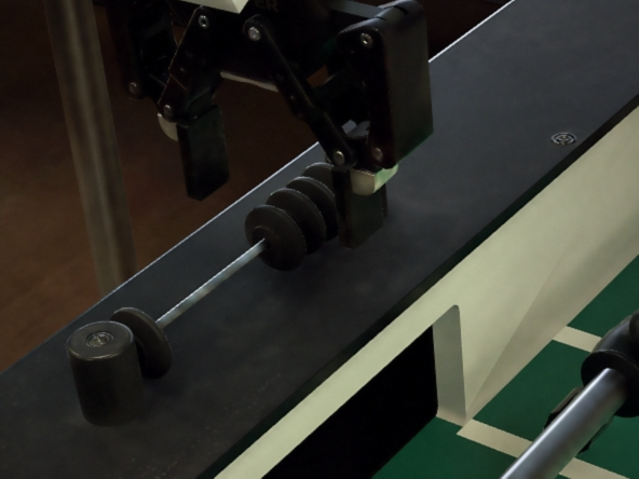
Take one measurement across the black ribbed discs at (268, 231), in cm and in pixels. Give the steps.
True span ≈ 3.1 cm
Endpoints: (249, 212), (301, 264)
Span in the image = √((301 - 249)² + (264 - 212)²) = 74 px
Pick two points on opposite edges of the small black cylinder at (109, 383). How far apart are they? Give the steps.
True span ≈ 4.1 cm
Endpoints: (95, 322), (119, 424)
Span in the image = √((119 - 95)² + (424 - 322)²) = 105 px
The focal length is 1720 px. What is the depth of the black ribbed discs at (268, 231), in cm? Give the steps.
Depth = focal length × true span / span in the image = 1720 × 3.1 / 74 = 72.1 cm
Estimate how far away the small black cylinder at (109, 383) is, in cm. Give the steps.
Depth = focal length × true span / span in the image = 1720 × 4.1 / 105 = 67.2 cm
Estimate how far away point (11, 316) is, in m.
2.310
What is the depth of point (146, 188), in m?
2.565
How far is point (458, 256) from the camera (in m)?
0.748
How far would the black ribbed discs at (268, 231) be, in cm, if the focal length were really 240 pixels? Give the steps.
Depth = focal length × true span / span in the image = 240 × 3.1 / 74 = 10.1 cm
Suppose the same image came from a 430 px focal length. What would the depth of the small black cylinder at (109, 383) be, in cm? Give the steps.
Depth = focal length × true span / span in the image = 430 × 4.1 / 105 = 16.8 cm
